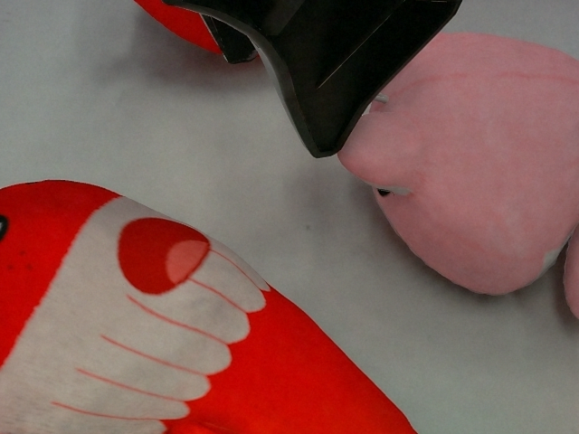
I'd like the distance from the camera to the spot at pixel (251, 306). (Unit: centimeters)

~31.3 cm

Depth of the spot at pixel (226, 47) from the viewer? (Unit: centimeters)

~38.2 cm

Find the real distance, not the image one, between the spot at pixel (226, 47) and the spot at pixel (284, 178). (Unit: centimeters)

~8.8 cm

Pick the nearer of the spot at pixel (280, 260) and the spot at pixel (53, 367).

the spot at pixel (53, 367)

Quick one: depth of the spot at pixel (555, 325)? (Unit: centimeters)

~40.0 cm

